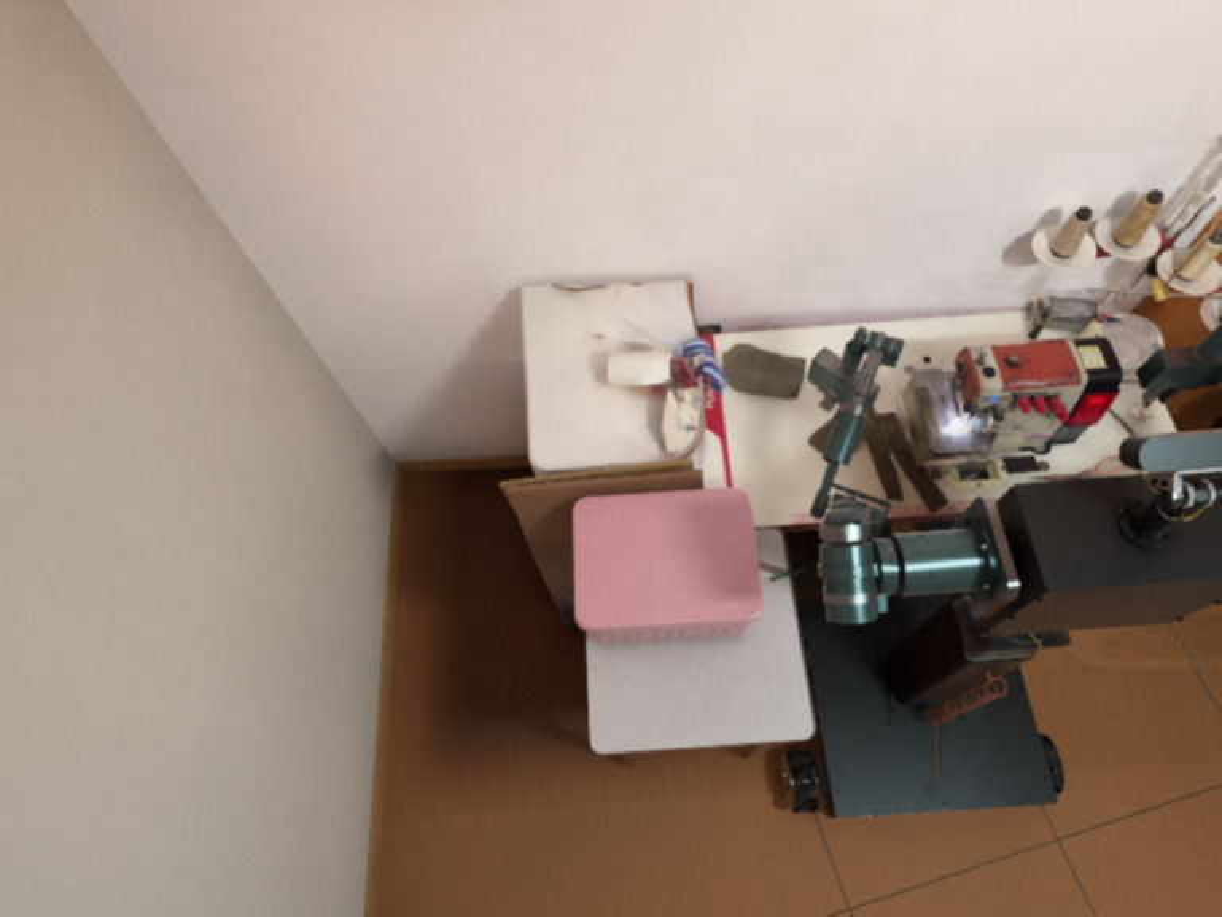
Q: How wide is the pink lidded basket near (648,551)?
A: 1.2 ft
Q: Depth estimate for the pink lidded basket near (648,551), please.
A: 5.1 ft
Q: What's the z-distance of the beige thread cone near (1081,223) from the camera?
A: 5.2 ft
